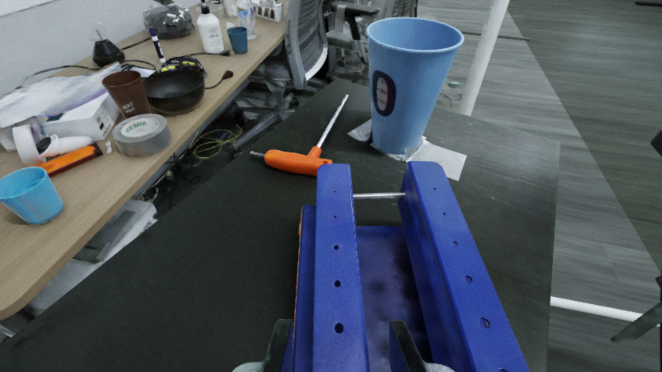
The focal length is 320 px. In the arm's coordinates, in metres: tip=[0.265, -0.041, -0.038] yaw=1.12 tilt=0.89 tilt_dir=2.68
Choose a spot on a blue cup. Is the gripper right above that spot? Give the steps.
Blue cup: at (416, 50)
Going straight down, the gripper lands at: (338, 367)
Gap right in the picture ~ 0.069 m
Gap up in the picture ~ 0.199 m
Picture right, in the arm's axes = (cos(yaw), sin(yaw)) = (cos(1.12), sin(1.12)) = (0.436, 0.900)
Picture up, in the arm's axes = (-sin(yaw), cos(yaw)) = (-0.900, 0.436)
Move = gap right * picture right + gap up * picture up = 0.069 * (0.436, 0.900) + 0.199 * (-0.900, 0.436) = (-0.149, 0.149) m
New position = tip + move = (0.265, -0.041) + (-0.149, 0.149) = (0.116, 0.108) m
Length of the move = sqrt((-0.149)**2 + 0.149**2) = 0.211 m
Lined up (within 0.02 m)? 0.211 >= 0.02, so no
